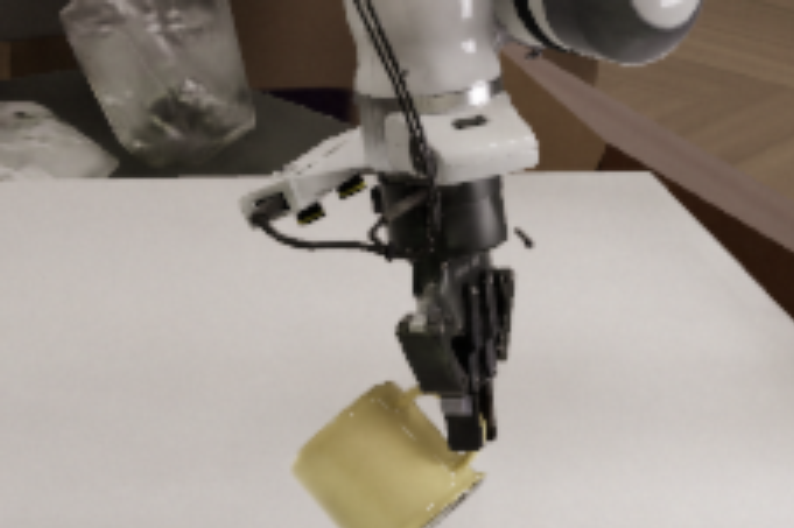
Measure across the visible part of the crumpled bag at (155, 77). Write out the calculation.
Real size ≈ 13.7 cm
Edge pixels: (95, 92), (240, 58)
Size in pixels = √((240 - 95)² + (92 - 58)²) = 149 px
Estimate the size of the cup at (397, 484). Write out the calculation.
Real size ≈ 8.9 cm
Edge pixels: (339, 416), (434, 527)
Size in pixels = √((434 - 339)² + (527 - 416)²) = 146 px
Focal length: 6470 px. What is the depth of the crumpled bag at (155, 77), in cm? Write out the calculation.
Distance = focal length · real size / size in pixels = 6470 · 13.7 / 149 = 594.9 cm
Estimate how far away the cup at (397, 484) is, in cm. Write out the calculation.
Distance = focal length · real size / size in pixels = 6470 · 8.9 / 146 = 394.4 cm
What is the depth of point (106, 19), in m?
5.649
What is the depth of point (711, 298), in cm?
459.2
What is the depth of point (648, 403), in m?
4.373
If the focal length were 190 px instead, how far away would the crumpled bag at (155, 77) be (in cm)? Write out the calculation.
Distance = focal length · real size / size in pixels = 190 · 13.7 / 149 = 17.5 cm
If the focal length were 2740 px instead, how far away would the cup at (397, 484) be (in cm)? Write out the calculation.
Distance = focal length · real size / size in pixels = 2740 · 8.9 / 146 = 167.0 cm
